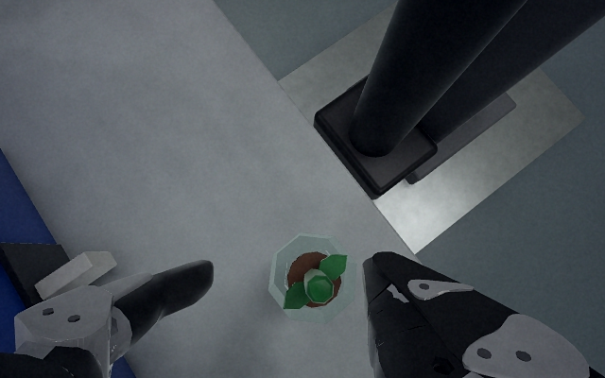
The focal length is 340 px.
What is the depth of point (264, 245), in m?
0.228
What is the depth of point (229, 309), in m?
0.221
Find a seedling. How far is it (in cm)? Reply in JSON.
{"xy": [316, 285], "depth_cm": 12.4}
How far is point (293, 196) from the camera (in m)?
0.234
